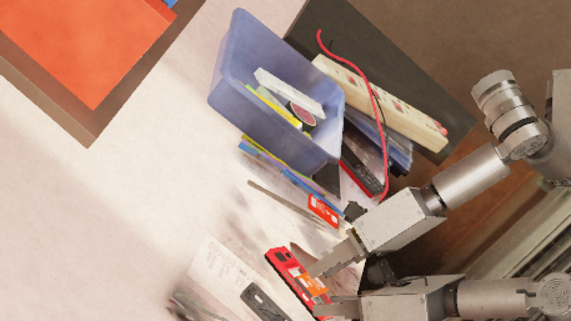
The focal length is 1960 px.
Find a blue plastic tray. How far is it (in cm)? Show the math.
Pixel: (299, 154)
Endpoints: (218, 50), (340, 148)
Span in pixels = sqrt((340 - 218)**2 + (148 - 50)**2) = 156 px
Real span ~ 22.7 cm
Depth = focal length * real span / span in pixels = 1960 * 22.7 / 156 = 285.2 cm
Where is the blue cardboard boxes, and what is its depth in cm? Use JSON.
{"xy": [370, 148], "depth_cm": 295.7}
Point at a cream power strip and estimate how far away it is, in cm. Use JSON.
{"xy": [412, 128], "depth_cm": 303.6}
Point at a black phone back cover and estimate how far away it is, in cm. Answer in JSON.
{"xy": [249, 297], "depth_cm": 236.4}
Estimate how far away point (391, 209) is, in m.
2.375
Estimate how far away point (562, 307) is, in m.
2.338
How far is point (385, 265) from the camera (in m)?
2.434
